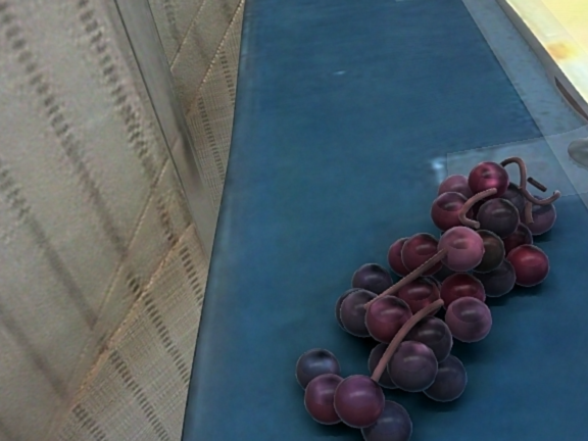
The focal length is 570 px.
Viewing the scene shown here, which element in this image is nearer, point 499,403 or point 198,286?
point 499,403

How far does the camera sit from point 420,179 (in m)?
0.332

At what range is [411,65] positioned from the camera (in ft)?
1.411

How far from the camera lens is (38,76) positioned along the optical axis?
1.656ft

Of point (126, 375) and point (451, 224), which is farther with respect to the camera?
point (126, 375)

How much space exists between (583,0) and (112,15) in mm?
409

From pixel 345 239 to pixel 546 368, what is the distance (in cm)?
11.6

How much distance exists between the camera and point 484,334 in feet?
0.741

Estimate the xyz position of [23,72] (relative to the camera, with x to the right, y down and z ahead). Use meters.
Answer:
(-0.232, -0.127, 0.495)

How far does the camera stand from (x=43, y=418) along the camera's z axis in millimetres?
655

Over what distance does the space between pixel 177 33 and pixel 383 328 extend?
1006 mm

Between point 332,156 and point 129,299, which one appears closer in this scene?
point 332,156

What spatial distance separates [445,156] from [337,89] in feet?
0.375

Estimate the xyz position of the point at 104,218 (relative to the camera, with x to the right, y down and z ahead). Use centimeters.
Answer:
(-20.1, -0.2, 61.1)

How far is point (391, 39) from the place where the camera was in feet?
1.533

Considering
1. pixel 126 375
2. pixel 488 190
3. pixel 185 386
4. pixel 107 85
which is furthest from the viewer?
pixel 185 386

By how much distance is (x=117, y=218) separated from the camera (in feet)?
2.046

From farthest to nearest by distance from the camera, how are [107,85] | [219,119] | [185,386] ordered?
[219,119]
[185,386]
[107,85]

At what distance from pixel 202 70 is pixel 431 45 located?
0.789m

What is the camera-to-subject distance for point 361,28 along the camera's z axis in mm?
491

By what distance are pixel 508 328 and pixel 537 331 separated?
12 mm

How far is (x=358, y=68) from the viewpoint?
1.441ft

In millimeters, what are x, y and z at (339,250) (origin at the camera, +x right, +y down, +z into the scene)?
(24, 16, 299)
